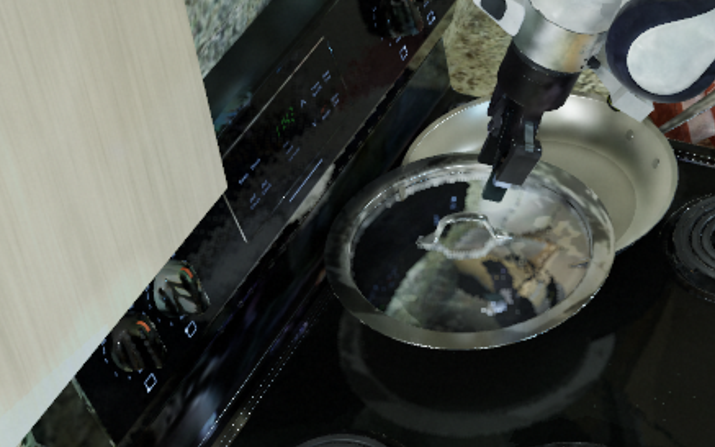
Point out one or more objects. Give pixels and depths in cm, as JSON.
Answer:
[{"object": "glass pan lid", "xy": [386, 270], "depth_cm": 167.0}]

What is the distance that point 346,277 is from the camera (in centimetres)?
166.5

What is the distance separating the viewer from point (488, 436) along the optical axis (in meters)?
1.57

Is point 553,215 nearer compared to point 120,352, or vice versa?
point 120,352

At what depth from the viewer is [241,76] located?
1585 millimetres

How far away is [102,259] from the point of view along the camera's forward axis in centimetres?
96.2

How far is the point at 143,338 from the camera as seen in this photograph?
4.545 ft

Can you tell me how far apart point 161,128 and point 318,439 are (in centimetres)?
65.1

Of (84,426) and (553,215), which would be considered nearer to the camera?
(84,426)

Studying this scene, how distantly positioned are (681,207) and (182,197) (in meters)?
0.91

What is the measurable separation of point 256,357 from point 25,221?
79.8 cm

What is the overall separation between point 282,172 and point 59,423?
35.2cm

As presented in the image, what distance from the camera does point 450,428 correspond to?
1.58 m

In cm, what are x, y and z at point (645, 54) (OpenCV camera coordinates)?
(24.7, -14.4, 134.1)

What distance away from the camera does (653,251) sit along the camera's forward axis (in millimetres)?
1743

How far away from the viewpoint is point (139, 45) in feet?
3.11

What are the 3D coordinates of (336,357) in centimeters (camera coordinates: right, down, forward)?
(-2.3, 14.5, 167.6)
